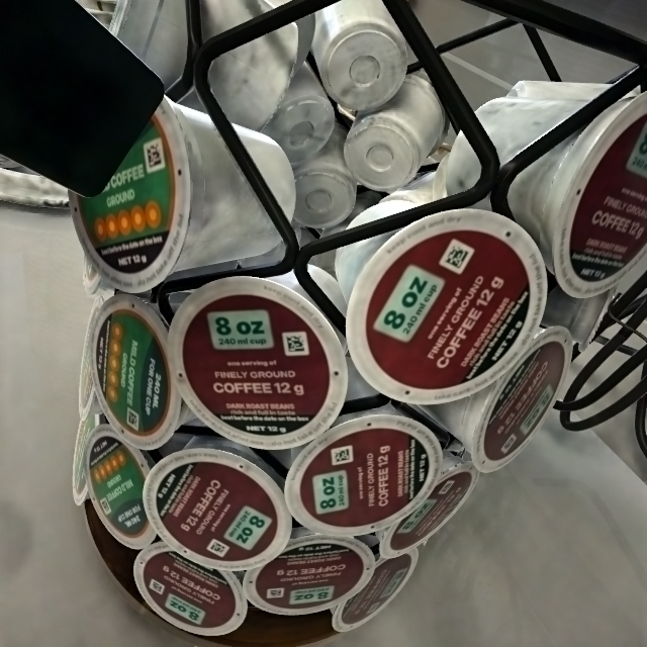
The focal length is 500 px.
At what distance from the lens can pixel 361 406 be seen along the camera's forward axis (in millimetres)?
143

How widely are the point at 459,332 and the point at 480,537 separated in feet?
0.853

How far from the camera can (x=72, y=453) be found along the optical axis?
0.955ft

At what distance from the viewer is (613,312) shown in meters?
0.331

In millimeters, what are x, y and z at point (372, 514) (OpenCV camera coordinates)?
(16, 61, 160)

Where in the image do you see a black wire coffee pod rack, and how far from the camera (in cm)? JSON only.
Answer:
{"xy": [615, 37], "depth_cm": 10.0}

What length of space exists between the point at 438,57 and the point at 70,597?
0.880 feet

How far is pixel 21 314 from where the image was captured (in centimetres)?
36.3

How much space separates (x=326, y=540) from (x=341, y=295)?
89mm

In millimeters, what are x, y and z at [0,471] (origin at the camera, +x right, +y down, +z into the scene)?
(-176, 81, 271)

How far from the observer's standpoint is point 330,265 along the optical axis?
0.877ft

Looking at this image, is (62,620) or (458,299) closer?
(458,299)

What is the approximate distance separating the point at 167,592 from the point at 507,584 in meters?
0.210

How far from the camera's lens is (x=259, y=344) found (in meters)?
0.127

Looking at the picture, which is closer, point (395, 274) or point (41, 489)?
point (395, 274)

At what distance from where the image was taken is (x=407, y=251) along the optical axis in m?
0.108

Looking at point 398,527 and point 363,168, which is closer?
point 398,527

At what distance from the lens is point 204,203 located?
0.111 m
